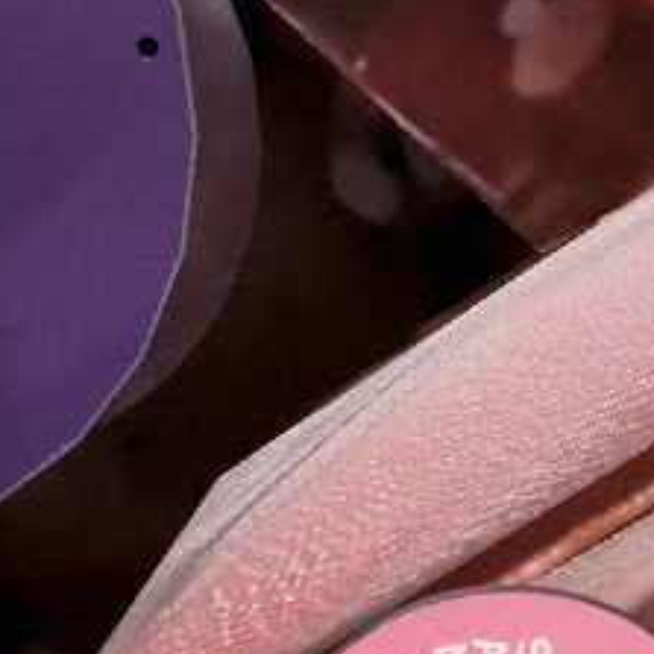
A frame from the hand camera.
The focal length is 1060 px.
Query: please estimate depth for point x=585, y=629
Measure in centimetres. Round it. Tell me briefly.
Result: From the lens, point x=585, y=629 is about 19 centimetres away.
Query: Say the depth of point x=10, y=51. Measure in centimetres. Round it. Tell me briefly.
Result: The camera is separated from point x=10, y=51 by 67 centimetres.
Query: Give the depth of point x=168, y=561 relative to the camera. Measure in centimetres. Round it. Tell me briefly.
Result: Point x=168, y=561 has a depth from the camera of 44 centimetres.
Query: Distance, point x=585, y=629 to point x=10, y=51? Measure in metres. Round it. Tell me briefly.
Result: The distance separating point x=585, y=629 and point x=10, y=51 is roughly 0.58 metres.
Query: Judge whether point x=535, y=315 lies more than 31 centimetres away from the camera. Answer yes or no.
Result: yes
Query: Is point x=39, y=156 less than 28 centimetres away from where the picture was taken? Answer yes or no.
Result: no
